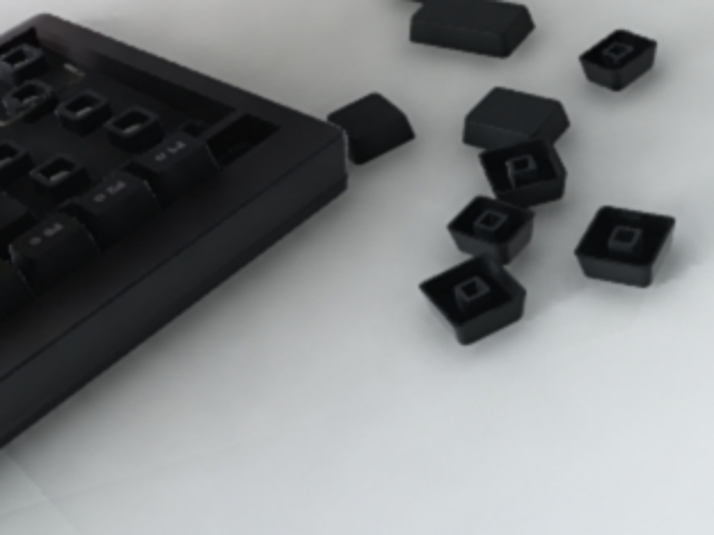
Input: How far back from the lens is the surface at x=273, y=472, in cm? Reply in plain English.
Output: 29.6 cm, roughly.
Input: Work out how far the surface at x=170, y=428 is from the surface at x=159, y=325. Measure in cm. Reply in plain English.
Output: About 3.1 cm apart.
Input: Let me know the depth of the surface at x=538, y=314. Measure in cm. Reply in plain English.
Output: Around 31.5 cm.
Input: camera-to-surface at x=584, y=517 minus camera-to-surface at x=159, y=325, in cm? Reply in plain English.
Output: Approximately -6.2 cm.
